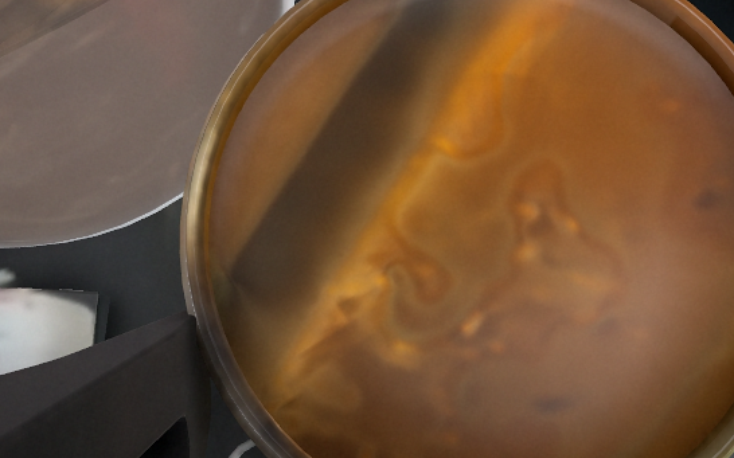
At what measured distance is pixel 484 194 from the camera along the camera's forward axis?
0.121m

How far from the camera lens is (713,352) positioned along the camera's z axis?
11.6 cm

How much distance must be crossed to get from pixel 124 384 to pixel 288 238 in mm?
37

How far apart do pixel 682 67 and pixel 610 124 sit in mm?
11

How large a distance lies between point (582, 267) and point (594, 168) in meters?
0.012

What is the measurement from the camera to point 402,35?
0.407ft

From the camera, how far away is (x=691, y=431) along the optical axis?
0.374 feet

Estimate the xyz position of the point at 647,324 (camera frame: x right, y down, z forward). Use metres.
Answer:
(0.033, 0.011, 0.117)

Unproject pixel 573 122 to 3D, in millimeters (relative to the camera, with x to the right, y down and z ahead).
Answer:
(25, -13, 122)

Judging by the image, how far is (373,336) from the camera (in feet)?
0.386

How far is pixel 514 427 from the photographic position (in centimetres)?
11.5

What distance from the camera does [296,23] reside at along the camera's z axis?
119mm

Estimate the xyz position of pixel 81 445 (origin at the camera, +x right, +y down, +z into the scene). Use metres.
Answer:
(-0.022, 0.016, 0.077)

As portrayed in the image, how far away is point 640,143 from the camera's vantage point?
4.78 inches

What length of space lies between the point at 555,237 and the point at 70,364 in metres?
0.059

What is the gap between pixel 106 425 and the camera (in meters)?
0.083
